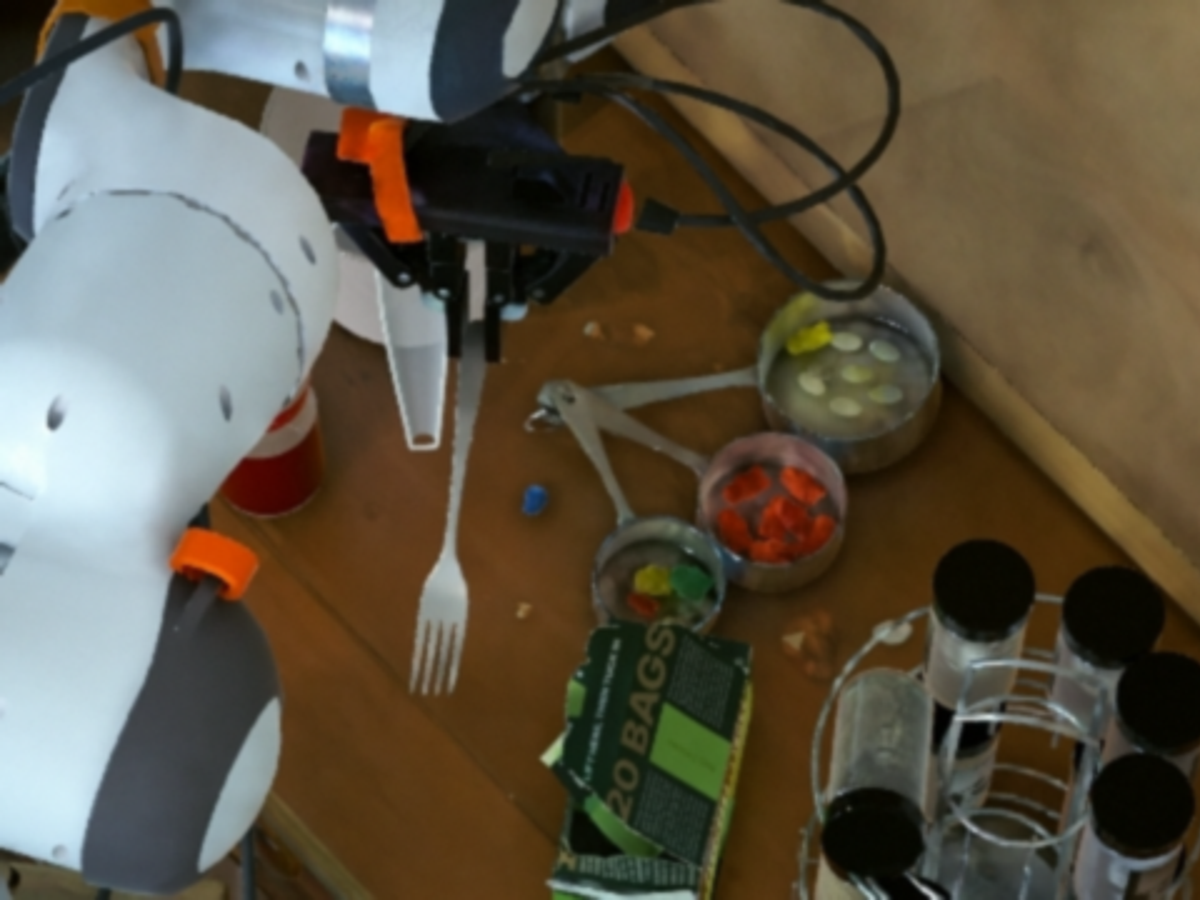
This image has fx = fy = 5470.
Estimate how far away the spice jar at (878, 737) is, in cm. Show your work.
Physical size ≈ 4.1 cm
Edge pixels: (835, 733), (929, 743)
Size in the image = √((929 - 835)² + (743 - 733)²) = 95 px
Depth = focal length · physical size / size in the image = 5470 · 4.1 / 95 = 236.1 cm
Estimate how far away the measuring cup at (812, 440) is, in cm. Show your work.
Physical size ≈ 16.5 cm
Edge pixels: (617, 511), (939, 395)
Size in the image = √((939 - 617)² + (511 - 395)²) = 342 px
Depth = focal length · physical size / size in the image = 5470 · 16.5 / 342 = 263.9 cm
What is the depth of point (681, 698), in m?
2.471
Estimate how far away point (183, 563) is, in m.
1.919
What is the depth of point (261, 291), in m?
1.963
